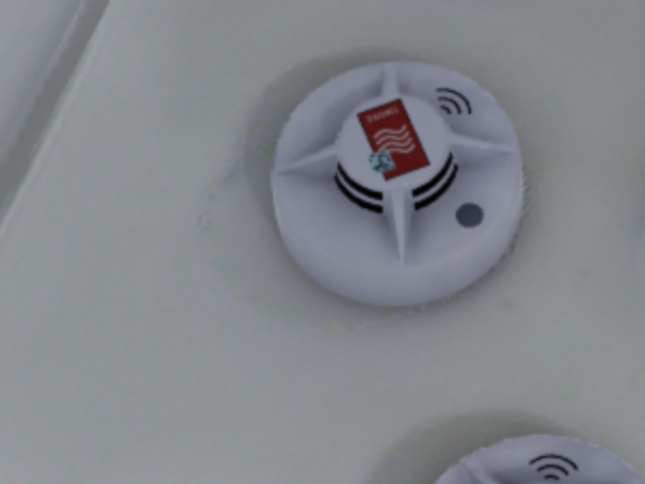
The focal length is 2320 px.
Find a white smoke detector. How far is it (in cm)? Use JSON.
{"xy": [416, 220], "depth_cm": 87.2}
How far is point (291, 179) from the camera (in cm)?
88.5
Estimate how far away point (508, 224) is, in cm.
88.0
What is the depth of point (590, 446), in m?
0.829
